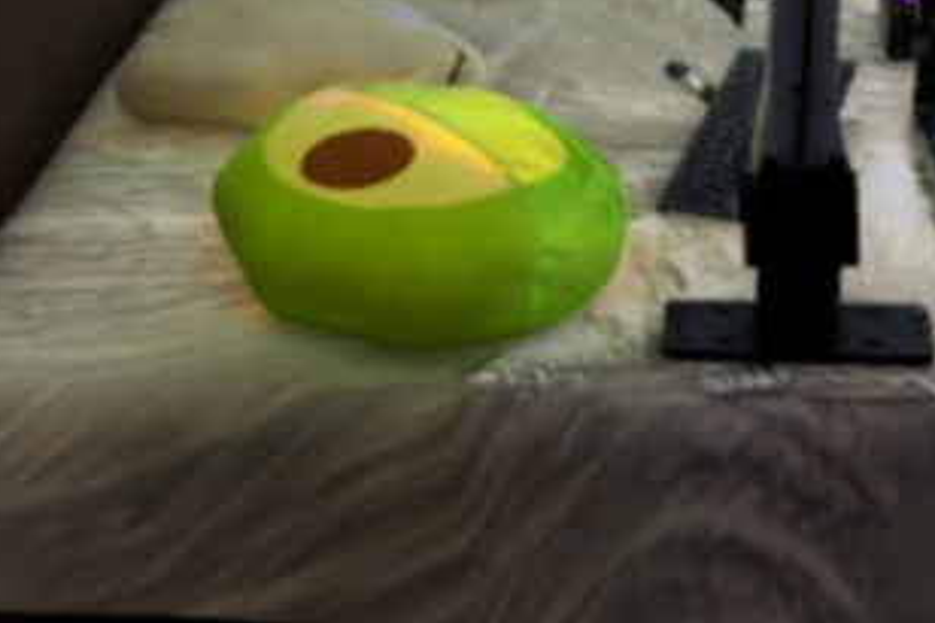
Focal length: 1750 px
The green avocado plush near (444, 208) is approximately 0.33 m in width.
